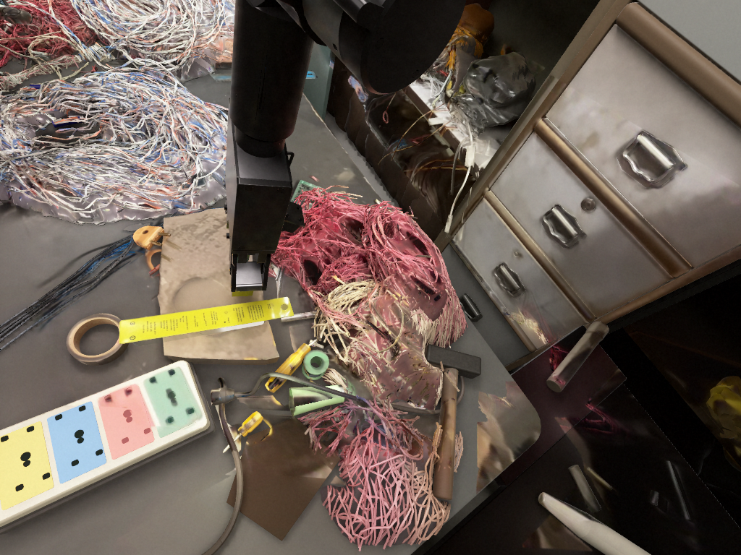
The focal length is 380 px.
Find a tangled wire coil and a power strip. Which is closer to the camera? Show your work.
Tangled wire coil: at (103, 179), depth ≈ 53.7 cm
Power strip: at (115, 435), depth ≈ 39.6 cm
Compare the depths: 39.6 < 53.7
Answer: power strip
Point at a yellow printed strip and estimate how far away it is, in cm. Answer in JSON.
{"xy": [252, 316], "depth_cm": 47.4}
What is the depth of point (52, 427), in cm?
38.6
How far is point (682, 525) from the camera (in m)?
0.591
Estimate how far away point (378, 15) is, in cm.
14.0
